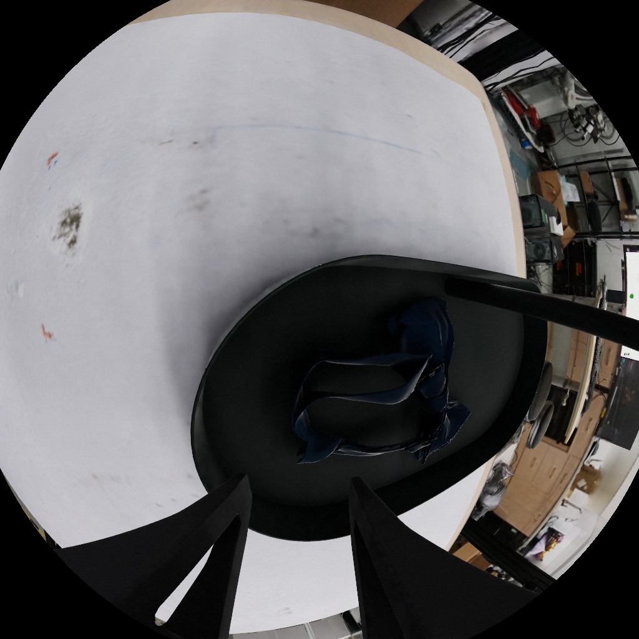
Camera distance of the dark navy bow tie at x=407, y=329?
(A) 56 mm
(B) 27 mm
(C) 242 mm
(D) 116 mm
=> (D) 116 mm
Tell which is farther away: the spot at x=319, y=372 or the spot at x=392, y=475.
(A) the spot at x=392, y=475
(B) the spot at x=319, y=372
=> (A) the spot at x=392, y=475
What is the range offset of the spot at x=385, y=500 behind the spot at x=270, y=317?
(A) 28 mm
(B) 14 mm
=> (A) 28 mm
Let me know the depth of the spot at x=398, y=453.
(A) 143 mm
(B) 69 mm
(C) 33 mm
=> (A) 143 mm
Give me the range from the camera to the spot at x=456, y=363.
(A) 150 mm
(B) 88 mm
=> (A) 150 mm
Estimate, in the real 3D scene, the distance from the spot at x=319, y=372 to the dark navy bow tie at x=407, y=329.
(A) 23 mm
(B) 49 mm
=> (B) 49 mm
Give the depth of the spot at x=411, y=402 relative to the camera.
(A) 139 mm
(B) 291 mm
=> (A) 139 mm
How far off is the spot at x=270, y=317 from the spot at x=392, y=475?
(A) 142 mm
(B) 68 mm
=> (A) 142 mm
